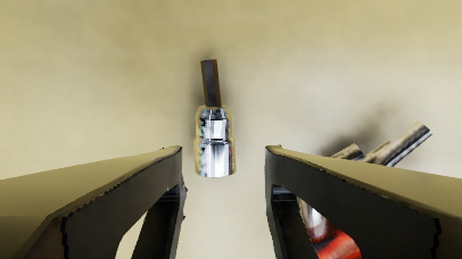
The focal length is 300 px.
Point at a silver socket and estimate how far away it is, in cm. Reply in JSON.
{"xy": [219, 156], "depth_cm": 11.1}
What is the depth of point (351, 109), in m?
0.122
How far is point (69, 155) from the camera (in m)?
0.127
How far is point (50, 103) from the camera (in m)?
0.122
